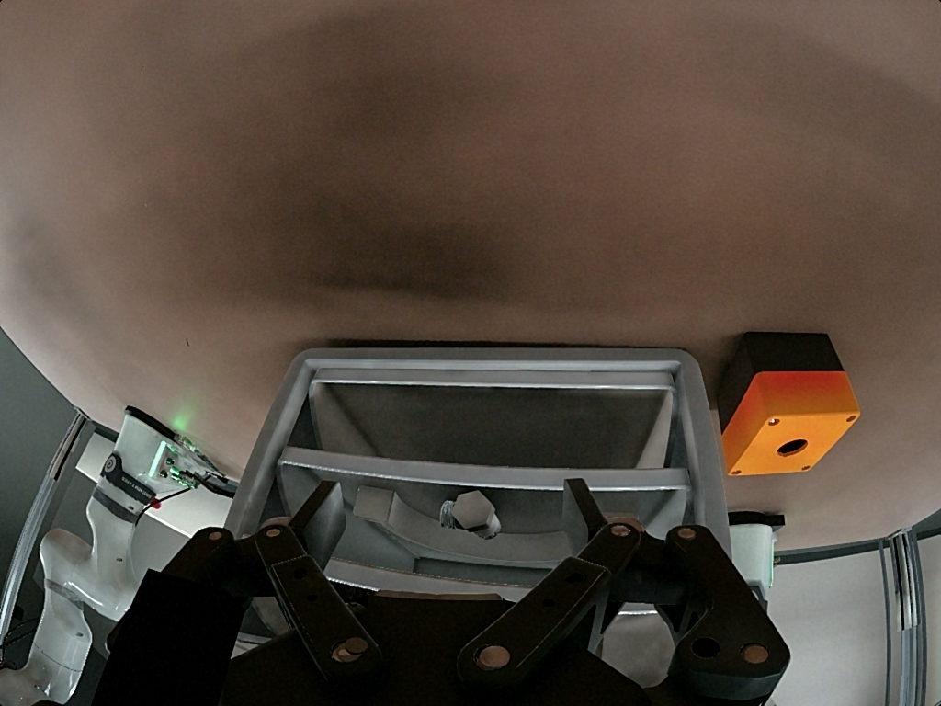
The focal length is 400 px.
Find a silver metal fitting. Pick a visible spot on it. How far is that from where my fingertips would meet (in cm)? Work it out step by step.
Where the fingertips would meet: pixel (456, 493), depth ~ 15.8 cm
Silver metal fitting: pixel (481, 518), depth ~ 23.1 cm
Ahead = object depth - fingertip depth = 23.1 - 15.8 = 7.3 cm
Right of the fingertips ~ 1.3 cm
Down from the fingertips ~ 4.3 cm
Distance = sqrt(ahead**2 + right**2 + down**2) = sqrt(7.3**2 + 1.3**2 + 4.3**2) = 8.6 cm
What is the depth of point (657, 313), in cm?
22.2
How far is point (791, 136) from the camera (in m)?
0.123
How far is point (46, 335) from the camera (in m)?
0.483
